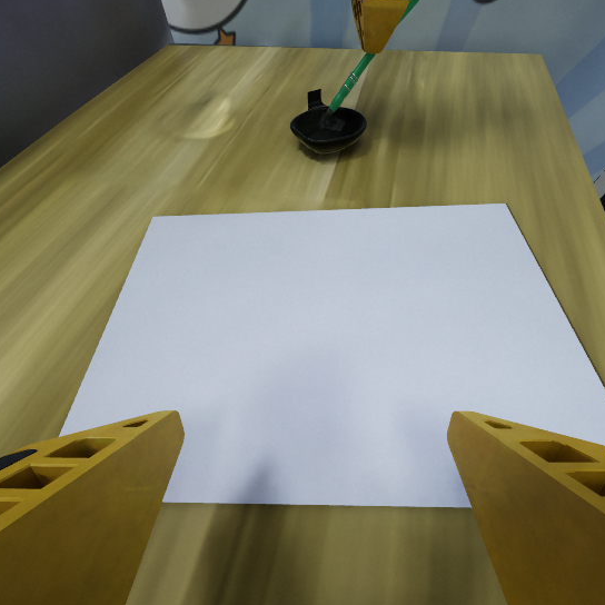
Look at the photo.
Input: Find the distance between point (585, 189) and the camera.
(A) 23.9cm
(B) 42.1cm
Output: (A)
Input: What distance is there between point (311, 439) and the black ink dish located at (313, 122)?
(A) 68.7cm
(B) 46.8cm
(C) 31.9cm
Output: (C)
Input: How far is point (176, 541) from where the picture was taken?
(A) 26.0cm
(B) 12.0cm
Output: (B)
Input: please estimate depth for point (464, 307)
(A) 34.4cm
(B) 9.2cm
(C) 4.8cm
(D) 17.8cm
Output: (D)
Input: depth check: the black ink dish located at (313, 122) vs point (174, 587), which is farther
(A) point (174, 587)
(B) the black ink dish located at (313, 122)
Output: (B)
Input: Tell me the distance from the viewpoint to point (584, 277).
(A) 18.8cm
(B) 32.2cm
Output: (A)
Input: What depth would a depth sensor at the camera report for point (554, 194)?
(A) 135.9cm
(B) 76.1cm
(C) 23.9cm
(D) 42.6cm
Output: (C)
